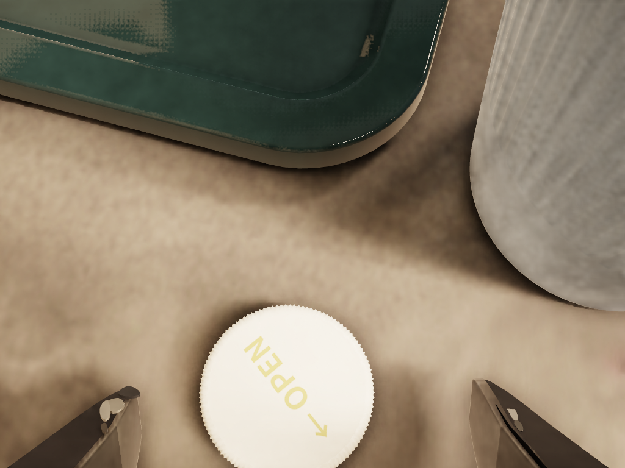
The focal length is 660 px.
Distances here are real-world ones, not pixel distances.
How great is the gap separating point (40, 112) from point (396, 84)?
3.01 inches

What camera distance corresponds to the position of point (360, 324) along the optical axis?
0.423ft

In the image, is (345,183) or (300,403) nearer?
(300,403)

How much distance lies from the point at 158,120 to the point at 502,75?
0.222ft

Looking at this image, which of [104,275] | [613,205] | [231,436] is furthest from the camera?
[104,275]

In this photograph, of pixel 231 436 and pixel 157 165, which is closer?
pixel 231 436

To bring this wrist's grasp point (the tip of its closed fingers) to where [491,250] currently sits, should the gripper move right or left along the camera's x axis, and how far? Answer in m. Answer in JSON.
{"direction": "right", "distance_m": 0.036}

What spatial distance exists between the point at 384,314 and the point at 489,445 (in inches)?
1.44

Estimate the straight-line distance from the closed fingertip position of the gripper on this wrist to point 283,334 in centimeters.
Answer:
1.5

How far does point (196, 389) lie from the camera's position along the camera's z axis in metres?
0.12

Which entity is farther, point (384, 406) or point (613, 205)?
point (384, 406)

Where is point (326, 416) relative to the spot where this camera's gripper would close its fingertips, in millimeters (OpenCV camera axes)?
(2, 0, -1)

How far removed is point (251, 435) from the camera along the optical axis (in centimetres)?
10.9

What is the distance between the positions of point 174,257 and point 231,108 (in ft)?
0.10

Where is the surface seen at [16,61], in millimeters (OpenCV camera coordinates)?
(-60, -35, 132)

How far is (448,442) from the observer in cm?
12.2

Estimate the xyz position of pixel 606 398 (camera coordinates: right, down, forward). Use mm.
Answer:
(56, 31, 125)

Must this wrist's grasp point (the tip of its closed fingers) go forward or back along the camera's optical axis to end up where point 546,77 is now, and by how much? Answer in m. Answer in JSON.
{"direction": "back", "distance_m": 0.035}

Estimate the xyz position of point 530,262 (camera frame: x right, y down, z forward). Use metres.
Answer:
(0.040, 0.005, 0.120)

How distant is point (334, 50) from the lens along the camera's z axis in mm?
139

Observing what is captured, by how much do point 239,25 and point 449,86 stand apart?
48 millimetres

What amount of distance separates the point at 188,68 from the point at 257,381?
66 mm

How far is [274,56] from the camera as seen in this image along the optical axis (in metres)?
0.14

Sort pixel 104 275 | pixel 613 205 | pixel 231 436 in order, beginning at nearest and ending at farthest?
pixel 613 205
pixel 231 436
pixel 104 275

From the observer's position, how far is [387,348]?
0.418 feet

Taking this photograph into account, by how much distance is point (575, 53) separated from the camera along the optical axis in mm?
68

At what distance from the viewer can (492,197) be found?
0.12 meters
